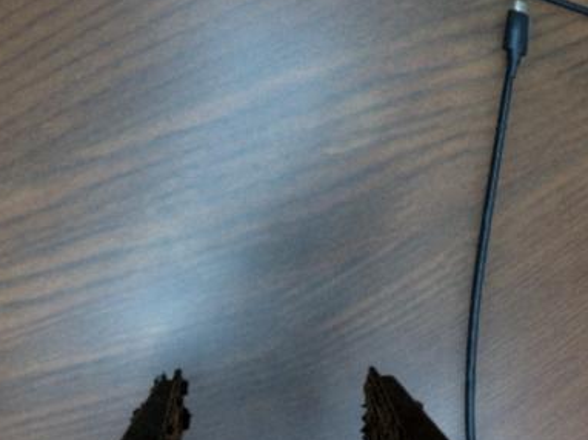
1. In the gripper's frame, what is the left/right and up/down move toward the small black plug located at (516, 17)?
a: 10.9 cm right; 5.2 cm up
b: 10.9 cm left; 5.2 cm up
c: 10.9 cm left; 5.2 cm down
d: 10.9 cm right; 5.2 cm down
a
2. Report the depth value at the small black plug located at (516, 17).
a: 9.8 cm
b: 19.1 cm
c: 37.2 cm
b
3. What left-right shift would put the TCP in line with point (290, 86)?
1.0 cm right
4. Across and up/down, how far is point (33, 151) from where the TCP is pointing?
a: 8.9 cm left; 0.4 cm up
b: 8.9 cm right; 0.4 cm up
a
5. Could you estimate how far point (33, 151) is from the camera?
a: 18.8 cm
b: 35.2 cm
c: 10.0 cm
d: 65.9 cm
a
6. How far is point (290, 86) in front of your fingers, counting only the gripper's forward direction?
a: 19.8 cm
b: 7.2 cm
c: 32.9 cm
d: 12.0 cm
d
